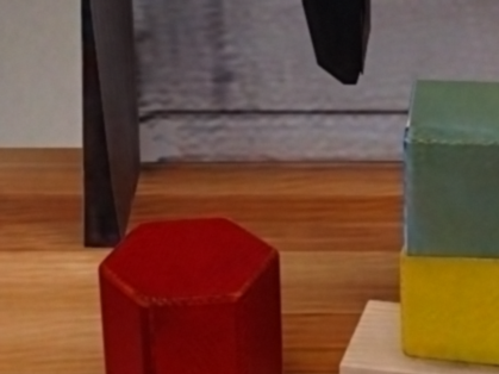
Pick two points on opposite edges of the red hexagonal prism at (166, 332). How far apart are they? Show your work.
Physical size ≈ 4.2 cm
Edge pixels: (102, 337), (282, 325)
Apparent size = √((282 − 102)² + (337 − 325)²) = 180 px
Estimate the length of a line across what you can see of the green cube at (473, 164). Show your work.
Physical size ≈ 4.1 cm
Edge pixels: (471, 258), (476, 81)
Apparent size = √((476 − 471)² + (258 − 81)²) = 177 px
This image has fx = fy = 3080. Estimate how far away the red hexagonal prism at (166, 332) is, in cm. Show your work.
Distance from the camera = focal length × physical size / apparent size = 3080 × 4.2 / 180 = 71.9 cm
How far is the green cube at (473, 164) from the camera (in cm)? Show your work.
Distance from the camera = focal length × physical size / apparent size = 3080 × 4.1 / 177 = 71.3 cm
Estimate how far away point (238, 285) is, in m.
0.707
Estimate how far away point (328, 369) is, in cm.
75.3
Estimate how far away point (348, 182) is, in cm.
83.2
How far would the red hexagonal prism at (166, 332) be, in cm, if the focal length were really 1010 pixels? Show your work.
Distance from the camera = focal length × physical size / apparent size = 1010 × 4.2 / 180 = 23.6 cm
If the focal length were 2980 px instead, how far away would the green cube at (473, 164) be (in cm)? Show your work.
Distance from the camera = focal length × physical size / apparent size = 2980 × 4.1 / 177 = 69.0 cm
